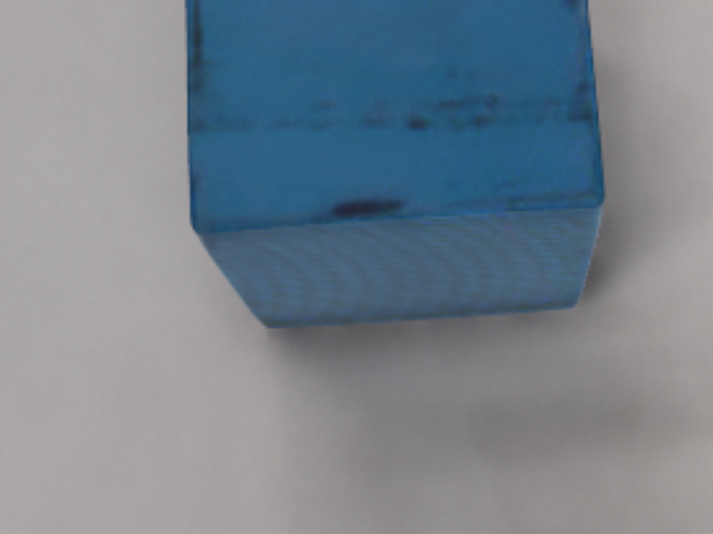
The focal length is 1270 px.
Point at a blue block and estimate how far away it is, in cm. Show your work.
Pixel: (446, 110)
Edge pixels: (187, 99), (593, 72)
Apparent size = sqrt((593 - 187)^2 + (99 - 72)^2) = 407 px
Actual size: about 5.0 cm
Depth = focal length * actual size / apparent size = 1270 * 5.0 / 407 = 15.6 cm
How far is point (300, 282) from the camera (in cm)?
17.5
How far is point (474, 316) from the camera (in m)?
0.200
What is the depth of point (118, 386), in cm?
19.8
